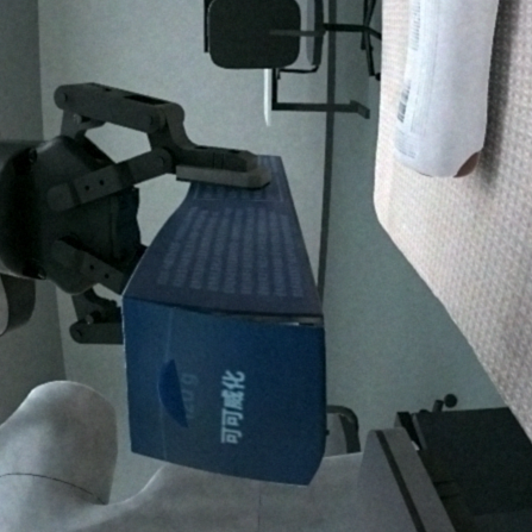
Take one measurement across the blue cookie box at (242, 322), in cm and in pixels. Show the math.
Real size ≈ 4.8 cm
Endpoints: (122, 330), (323, 318)
Apparent size = √((323 - 122)² + (330 - 318)²) = 201 px
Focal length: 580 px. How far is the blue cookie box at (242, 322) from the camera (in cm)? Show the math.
Depth = focal length × real size / apparent size = 580 × 4.8 / 201 = 13.9 cm
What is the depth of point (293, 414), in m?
0.133
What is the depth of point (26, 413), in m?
0.517
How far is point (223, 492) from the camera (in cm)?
44.0
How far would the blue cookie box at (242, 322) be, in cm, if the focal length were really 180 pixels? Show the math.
Depth = focal length × real size / apparent size = 180 × 4.8 / 201 = 4.3 cm
